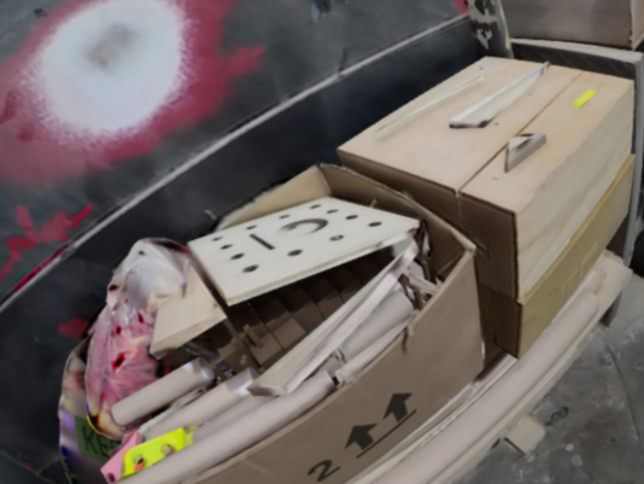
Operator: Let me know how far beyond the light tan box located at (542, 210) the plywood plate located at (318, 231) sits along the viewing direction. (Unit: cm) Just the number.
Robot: 6.4
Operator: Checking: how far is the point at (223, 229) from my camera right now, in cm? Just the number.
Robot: 37.1
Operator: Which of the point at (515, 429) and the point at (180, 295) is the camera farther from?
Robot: point at (515, 429)
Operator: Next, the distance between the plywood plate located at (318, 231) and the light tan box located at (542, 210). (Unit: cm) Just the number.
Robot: 16.5
